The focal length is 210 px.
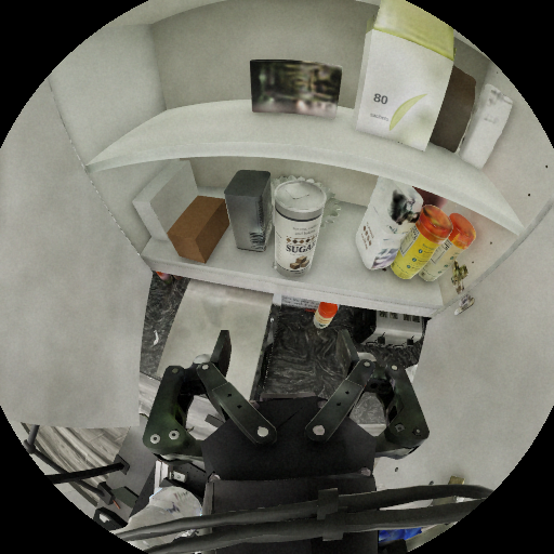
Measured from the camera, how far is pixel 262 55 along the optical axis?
26.2 cm

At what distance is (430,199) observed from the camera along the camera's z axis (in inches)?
13.65

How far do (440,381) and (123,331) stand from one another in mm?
631

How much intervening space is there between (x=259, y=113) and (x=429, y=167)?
0.896ft

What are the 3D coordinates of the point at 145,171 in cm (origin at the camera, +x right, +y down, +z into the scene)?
(-32.3, -25.9, 40.1)

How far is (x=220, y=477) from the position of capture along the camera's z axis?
0.185 feet

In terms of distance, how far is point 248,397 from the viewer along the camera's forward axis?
371 mm

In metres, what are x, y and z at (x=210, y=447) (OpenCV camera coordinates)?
(-0.031, 0.078, 0.071)

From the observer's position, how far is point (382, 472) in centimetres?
23.8

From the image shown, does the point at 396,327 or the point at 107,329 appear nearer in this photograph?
the point at 107,329

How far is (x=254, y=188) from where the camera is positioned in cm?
34.5

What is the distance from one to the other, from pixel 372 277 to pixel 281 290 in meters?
0.204

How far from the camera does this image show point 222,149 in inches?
8.24

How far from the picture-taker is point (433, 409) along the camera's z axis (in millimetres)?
242

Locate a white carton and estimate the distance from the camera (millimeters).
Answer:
(390, 70), 145 millimeters

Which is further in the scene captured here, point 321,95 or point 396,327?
point 396,327

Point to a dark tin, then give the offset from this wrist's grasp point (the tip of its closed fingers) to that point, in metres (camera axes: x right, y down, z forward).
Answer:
[285, 94], offset (0.007, -0.330, 0.066)

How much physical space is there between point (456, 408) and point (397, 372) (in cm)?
25.7
